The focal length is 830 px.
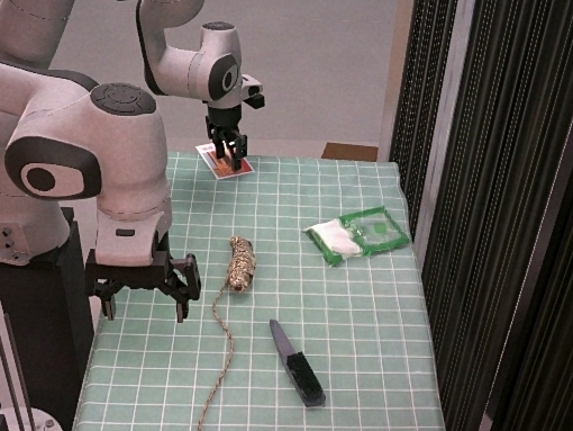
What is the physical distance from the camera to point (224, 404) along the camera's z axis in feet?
4.551

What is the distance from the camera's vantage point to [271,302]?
157.8 centimetres

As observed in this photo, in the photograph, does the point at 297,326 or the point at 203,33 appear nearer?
the point at 297,326

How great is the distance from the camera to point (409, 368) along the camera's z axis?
1461mm

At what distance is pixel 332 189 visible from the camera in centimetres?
185.1

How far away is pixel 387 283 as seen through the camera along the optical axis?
1.630 metres

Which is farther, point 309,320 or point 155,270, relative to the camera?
point 309,320

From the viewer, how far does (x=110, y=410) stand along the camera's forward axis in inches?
53.91

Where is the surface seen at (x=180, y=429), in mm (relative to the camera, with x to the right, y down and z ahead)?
(-173, 347, 1346)

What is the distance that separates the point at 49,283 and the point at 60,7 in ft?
1.940

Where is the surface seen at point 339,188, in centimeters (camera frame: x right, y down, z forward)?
(12.0, -6.0, 185.4)

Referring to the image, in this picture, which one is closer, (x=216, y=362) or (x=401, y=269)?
(x=216, y=362)

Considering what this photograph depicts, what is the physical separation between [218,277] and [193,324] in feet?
0.436

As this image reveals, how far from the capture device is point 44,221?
1.602 m

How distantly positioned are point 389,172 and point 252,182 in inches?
12.56

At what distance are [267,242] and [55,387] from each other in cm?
61.3

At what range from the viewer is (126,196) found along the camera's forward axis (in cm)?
93.0
